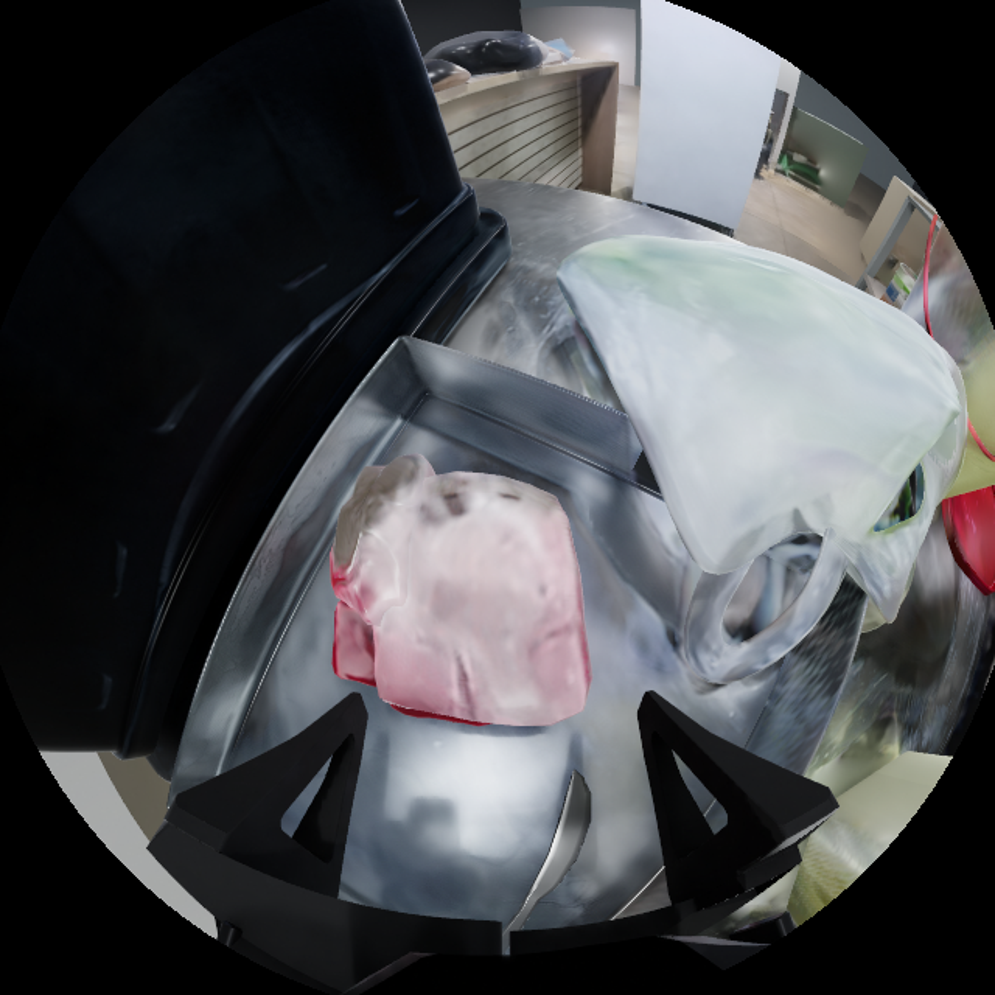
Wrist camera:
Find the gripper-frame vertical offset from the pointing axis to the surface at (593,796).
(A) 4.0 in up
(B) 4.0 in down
B
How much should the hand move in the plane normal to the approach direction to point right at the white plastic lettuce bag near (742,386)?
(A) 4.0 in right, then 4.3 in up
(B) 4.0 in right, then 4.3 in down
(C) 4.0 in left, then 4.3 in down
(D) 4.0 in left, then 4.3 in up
A
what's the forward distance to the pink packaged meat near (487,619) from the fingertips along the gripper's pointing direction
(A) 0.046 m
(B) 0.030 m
A
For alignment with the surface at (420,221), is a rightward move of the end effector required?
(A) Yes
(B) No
B
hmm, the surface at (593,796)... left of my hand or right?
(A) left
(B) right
B
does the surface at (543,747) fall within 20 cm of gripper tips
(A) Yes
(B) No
A
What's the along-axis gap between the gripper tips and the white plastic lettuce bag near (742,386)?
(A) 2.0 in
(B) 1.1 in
A
